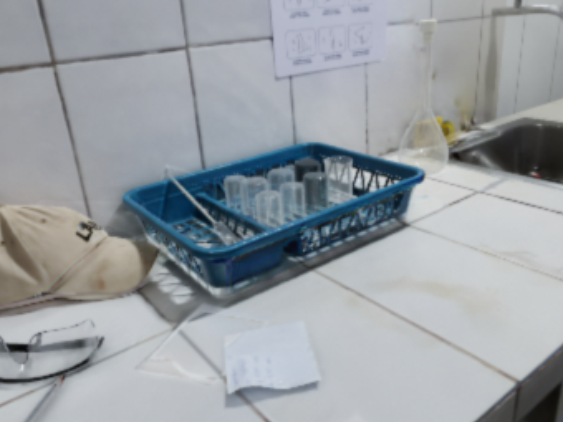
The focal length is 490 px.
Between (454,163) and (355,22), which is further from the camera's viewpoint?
(454,163)

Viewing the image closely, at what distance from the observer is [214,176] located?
2.847 feet

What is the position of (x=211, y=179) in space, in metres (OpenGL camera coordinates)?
(-0.123, 0.055, -0.865)

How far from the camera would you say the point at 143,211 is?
0.702 m

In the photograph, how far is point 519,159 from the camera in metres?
1.332

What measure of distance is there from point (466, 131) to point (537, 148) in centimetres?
21.7

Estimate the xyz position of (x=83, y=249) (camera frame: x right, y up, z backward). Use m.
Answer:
(-0.258, -0.049, -0.648)

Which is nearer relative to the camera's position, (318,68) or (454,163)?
(318,68)

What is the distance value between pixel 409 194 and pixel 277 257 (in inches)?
10.11

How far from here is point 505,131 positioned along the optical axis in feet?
4.161

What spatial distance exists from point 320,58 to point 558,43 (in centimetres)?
95.8

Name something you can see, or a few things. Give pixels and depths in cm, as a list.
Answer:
- blue basket (168, 201): 82.3 cm
- glass volumetric flask (426, 156): 96.2 cm
- beige cap (24, 245): 61.6 cm
- white paper (259, 359): 50.4 cm

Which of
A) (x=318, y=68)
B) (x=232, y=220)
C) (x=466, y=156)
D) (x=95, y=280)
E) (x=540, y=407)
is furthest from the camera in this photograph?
(x=466, y=156)

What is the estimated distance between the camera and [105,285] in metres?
0.641

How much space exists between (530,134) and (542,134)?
0.029 m

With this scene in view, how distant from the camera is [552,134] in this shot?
129.0 cm

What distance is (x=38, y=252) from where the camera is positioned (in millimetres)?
618

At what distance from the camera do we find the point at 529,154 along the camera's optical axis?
1.333 metres
